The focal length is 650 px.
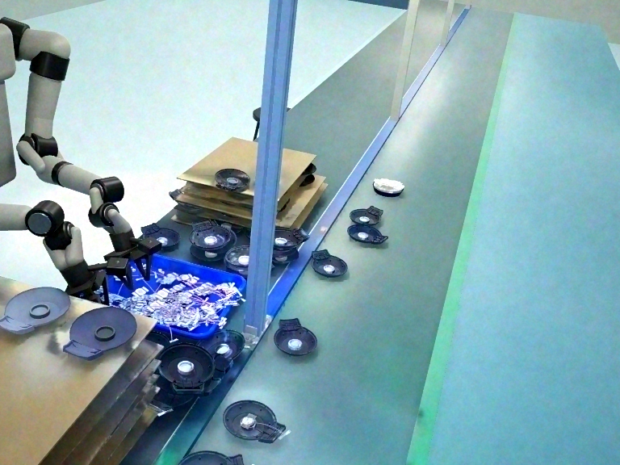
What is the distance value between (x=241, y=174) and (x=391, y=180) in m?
0.694

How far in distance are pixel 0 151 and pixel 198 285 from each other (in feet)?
1.988

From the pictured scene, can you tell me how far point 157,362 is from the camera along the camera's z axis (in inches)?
46.63

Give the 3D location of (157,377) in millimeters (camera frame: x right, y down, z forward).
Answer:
(-282, 269, 1206)

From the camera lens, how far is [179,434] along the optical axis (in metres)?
1.277

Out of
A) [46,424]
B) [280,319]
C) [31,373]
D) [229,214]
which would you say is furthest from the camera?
[229,214]

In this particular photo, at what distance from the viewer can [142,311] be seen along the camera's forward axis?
5.132 ft

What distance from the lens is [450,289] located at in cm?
183.7

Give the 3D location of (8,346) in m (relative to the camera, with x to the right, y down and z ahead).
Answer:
(-0.496, 0.188, 1.070)

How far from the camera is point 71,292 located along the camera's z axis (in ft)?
4.523

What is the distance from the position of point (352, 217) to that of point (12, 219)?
3.699ft

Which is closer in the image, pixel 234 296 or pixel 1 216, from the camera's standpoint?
pixel 1 216

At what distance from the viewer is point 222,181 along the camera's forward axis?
1.933m

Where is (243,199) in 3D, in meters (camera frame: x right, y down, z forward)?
(-0.199, -0.098, 1.942)

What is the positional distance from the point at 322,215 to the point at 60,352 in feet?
3.925

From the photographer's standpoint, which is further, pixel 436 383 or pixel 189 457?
pixel 436 383

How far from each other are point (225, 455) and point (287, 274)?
666 mm

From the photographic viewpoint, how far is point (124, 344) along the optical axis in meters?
1.103

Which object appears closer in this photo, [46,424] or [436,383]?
[46,424]

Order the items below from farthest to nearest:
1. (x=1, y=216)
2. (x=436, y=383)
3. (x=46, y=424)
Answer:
(x=436, y=383), (x=1, y=216), (x=46, y=424)

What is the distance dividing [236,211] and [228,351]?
1.872 ft

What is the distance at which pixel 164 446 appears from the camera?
4.099 ft

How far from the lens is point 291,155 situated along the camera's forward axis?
7.156 ft
